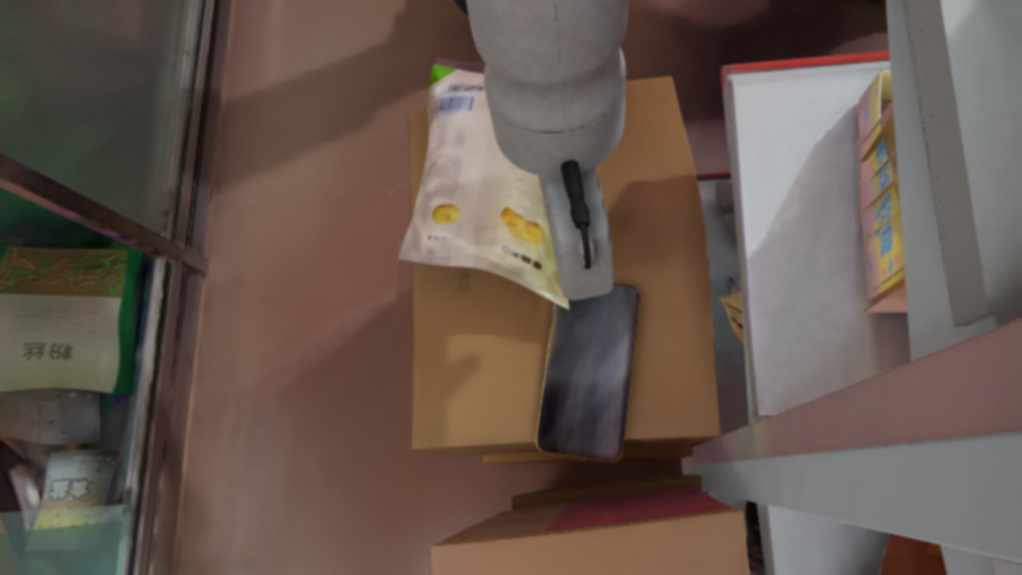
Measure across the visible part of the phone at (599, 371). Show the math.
True size ≈ 7.9 cm
Edges: (545, 365), (630, 375)
Size in the image = √((630 - 545)² + (375 - 365)²) = 86 px
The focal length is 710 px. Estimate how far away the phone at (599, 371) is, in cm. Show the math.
Distance = focal length · true size / size in the image = 710 · 7.9 / 86 = 65.2 cm
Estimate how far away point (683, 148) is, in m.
0.716
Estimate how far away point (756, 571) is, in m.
0.781
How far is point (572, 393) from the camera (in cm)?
65.8
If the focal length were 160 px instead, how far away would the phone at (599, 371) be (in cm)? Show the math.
Distance = focal length · true size / size in the image = 160 · 7.9 / 86 = 14.7 cm
